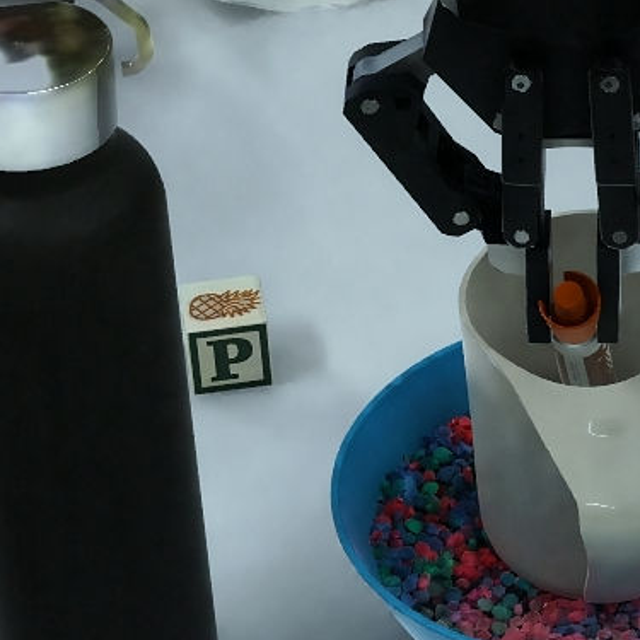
Please tell me whether the small wooden block near (224, 360) or the black water bottle near (89, 342) is farther from the camera. the small wooden block
Pixel (101, 38) — depth? Looks like 1.16 m.
Give me the depth of pixel (376, 243). It's 1.53 m away.
closer to camera: pixel (279, 364) or pixel (111, 482)? That would be pixel (111, 482).
Which is closest to the camera between pixel (420, 186) and pixel (422, 338)? Pixel (420, 186), it seems.
Give me the direct distance from the black water bottle near (89, 342) to pixel (279, 364). I'd say 0.29 m.
